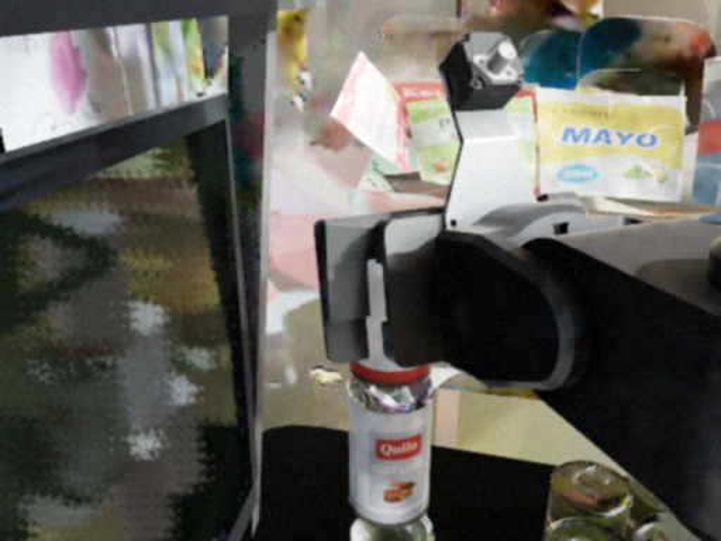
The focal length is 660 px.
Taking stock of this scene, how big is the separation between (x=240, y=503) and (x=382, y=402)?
0.463ft

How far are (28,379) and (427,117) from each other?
0.43 m

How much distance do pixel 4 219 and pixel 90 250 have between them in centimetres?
5.0

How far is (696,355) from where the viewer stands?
6.24 inches

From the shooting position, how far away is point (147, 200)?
0.30 m

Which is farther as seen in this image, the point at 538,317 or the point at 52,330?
the point at 52,330

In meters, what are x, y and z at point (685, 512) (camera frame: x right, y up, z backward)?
(0.084, -0.062, -0.169)

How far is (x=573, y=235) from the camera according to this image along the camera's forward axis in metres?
0.21

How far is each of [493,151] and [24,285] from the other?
0.625ft

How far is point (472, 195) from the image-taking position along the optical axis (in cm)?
28.4

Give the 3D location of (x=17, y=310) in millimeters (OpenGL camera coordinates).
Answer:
(-111, -13, -213)

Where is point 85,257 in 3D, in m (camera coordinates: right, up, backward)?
(-0.105, 0.005, -0.250)

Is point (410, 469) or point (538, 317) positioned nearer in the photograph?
point (538, 317)

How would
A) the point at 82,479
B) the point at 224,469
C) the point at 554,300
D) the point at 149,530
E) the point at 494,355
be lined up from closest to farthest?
the point at 554,300
the point at 494,355
the point at 82,479
the point at 149,530
the point at 224,469

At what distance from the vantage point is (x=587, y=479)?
0.45 m

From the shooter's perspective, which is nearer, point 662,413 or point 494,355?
point 662,413

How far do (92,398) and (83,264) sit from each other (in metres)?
0.05

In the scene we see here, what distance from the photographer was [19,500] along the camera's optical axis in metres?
0.22

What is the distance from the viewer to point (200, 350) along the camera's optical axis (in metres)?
0.37

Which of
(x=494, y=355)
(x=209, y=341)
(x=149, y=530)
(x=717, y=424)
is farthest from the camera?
(x=209, y=341)

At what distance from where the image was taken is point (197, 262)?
0.36 m

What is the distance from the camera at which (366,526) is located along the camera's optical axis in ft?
1.37

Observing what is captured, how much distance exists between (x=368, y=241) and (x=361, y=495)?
195mm
